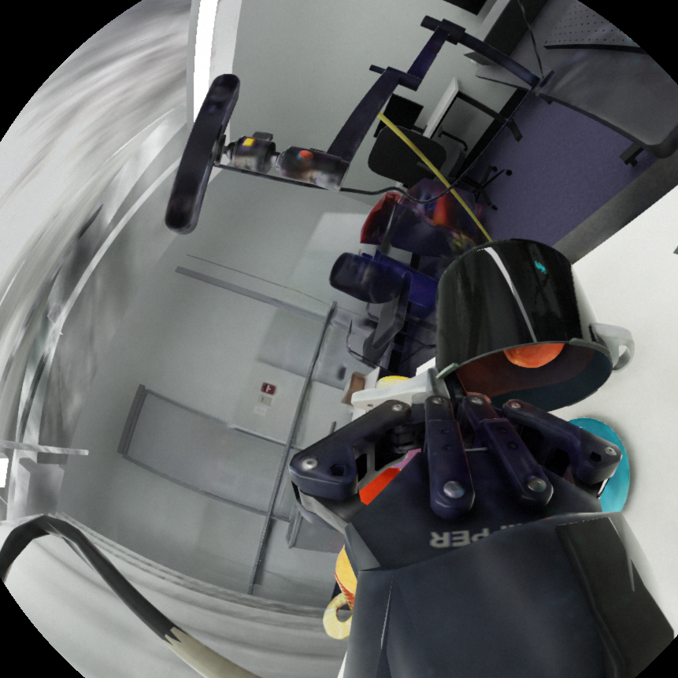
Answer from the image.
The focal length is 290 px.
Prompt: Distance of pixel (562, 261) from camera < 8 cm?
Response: no

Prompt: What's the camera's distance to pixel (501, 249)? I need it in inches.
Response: I'd estimate 6 in.

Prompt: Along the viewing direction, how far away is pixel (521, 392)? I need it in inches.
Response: Pixel (521, 392) sits about 8 in away.

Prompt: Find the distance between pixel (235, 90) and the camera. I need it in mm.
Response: Roughly 199 mm.

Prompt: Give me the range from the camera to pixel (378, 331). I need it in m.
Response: Its depth is about 1.98 m.

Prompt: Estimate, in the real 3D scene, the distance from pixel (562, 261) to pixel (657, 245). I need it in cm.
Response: It comes to 14 cm.

